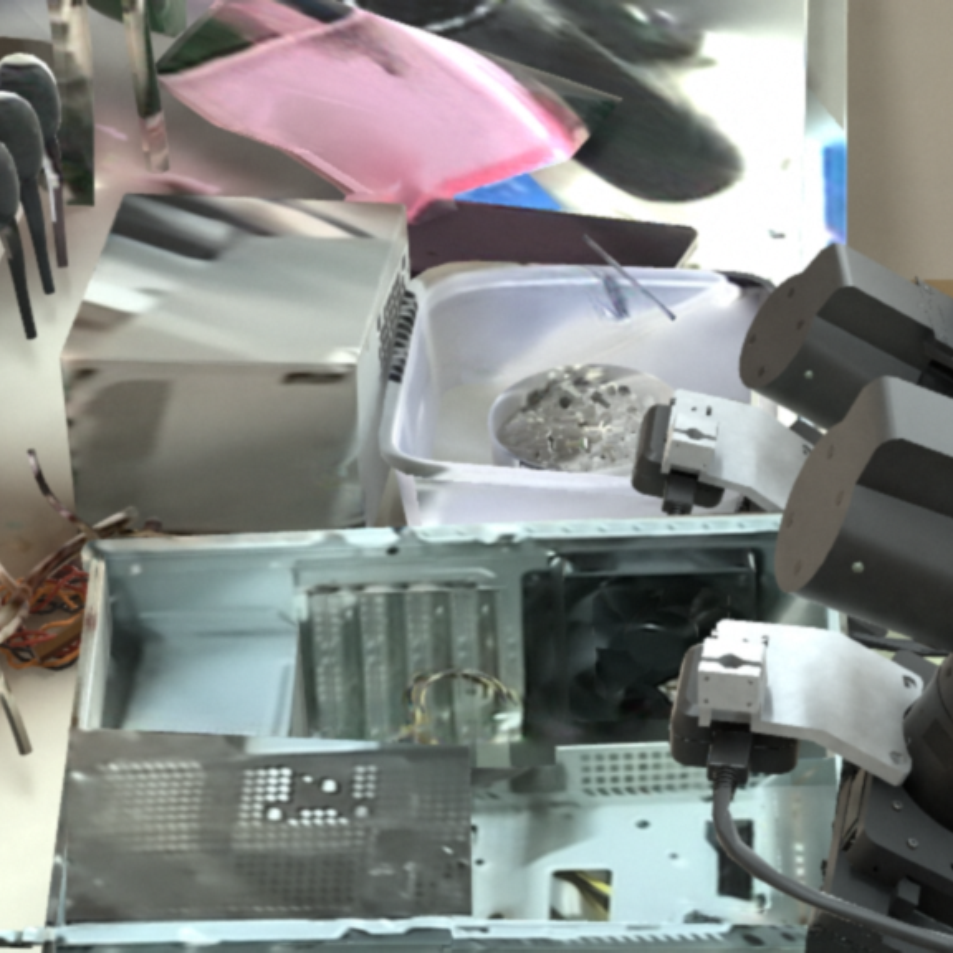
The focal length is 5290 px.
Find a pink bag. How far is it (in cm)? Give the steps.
Pixel: (361, 134)
Edges: (172, 44), (537, 169)
Size in pixels = sqrt((537 - 172)^2 + (169 - 44)^2) = 386 px
Real size: about 21.6 cm
Depth = focal length * real size / size in pixels = 5290 * 21.6 / 386 = 296.0 cm
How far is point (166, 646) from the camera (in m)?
2.30
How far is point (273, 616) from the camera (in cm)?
230.5
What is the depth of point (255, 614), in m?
2.31
